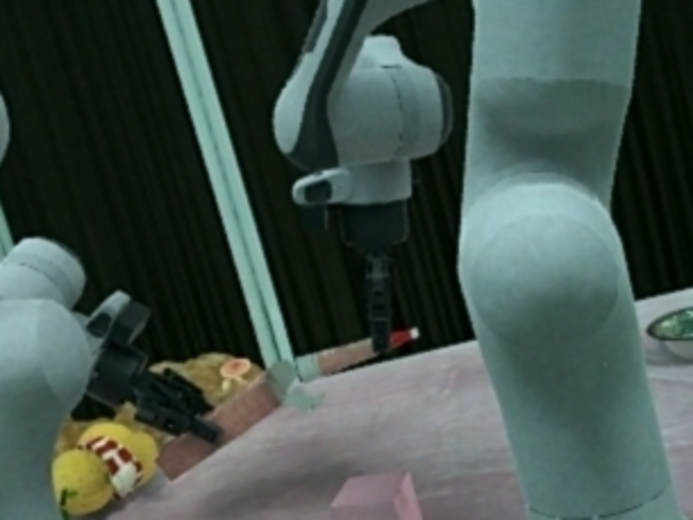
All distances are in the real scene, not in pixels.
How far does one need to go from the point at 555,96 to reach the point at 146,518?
925 mm

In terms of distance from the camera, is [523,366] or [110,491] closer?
[523,366]

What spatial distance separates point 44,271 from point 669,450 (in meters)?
0.717

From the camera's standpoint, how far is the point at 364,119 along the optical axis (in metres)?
1.130

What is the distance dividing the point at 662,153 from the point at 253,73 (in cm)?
75.9

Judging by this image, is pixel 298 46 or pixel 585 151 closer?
pixel 585 151

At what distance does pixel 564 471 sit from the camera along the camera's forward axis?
84.1cm

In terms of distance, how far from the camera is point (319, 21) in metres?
1.075

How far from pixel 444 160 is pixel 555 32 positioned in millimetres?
1389

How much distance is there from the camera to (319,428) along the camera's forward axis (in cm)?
164.7

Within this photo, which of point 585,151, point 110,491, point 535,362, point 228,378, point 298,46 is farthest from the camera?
point 298,46

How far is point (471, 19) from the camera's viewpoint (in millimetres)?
2073

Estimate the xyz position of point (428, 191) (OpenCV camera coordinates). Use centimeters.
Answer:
(15.2, -12.9, 217.5)

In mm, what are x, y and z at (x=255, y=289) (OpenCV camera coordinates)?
(-183, 59, 2285)

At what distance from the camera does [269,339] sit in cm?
230.7

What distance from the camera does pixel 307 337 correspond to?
2.309m

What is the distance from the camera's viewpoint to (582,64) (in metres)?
0.770

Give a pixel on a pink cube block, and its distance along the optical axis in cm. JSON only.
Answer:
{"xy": [382, 502], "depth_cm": 120.0}

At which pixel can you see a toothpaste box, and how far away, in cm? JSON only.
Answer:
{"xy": [271, 393], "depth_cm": 133.1}
